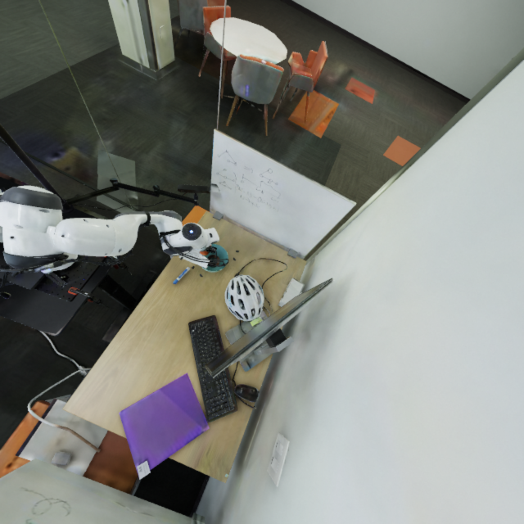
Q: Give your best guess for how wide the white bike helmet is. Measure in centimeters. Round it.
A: 20
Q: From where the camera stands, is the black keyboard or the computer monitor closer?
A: computer monitor
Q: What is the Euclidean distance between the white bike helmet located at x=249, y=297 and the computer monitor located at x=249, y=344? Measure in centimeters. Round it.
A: 47
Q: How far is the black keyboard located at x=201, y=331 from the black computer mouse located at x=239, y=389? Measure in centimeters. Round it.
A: 33
